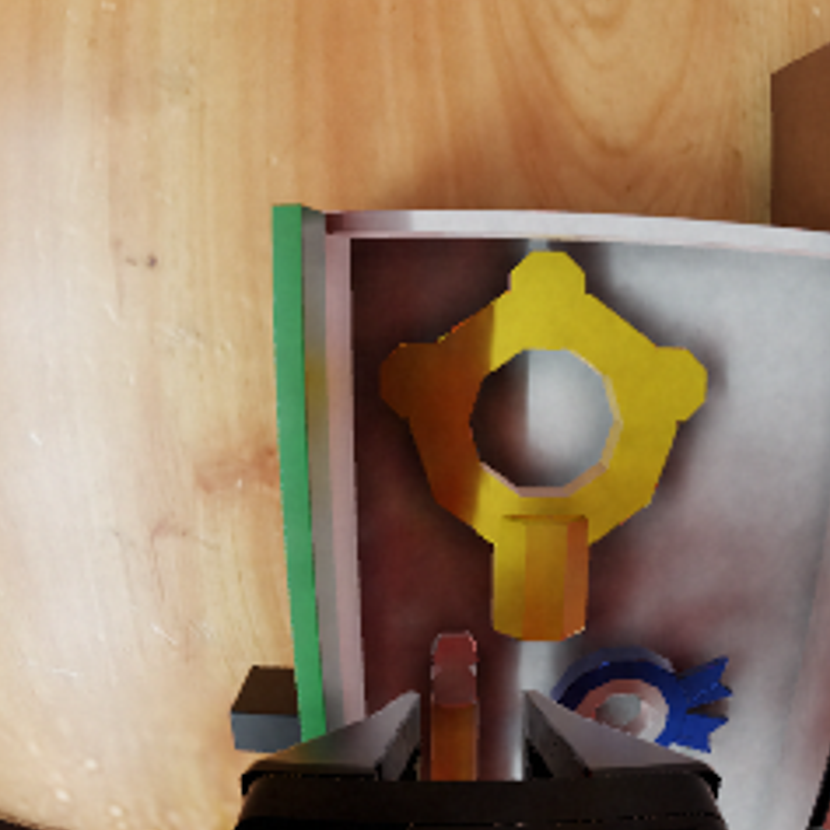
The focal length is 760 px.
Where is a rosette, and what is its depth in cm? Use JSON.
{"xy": [646, 677], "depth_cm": 18.5}
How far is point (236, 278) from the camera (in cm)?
17.7
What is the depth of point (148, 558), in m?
0.197
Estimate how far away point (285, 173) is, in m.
0.171
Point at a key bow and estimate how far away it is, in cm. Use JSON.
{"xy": [429, 383], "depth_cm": 16.0}
